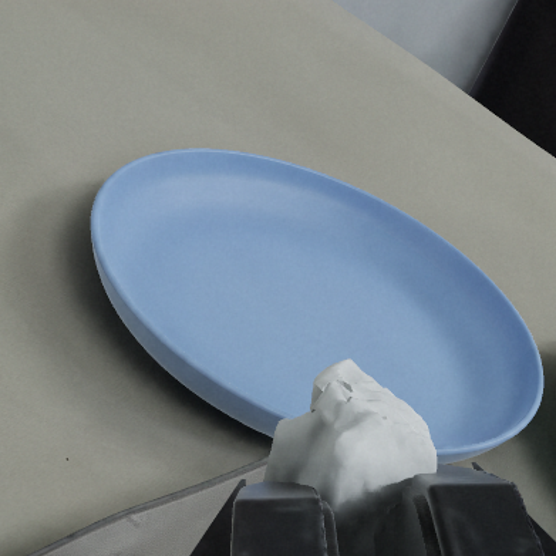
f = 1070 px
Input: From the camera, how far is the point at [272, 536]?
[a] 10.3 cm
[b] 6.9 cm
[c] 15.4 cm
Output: [b] 6.9 cm
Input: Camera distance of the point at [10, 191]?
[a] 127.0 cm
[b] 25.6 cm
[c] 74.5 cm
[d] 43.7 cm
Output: [d] 43.7 cm
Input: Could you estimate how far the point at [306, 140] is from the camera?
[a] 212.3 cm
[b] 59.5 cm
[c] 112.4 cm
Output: [b] 59.5 cm
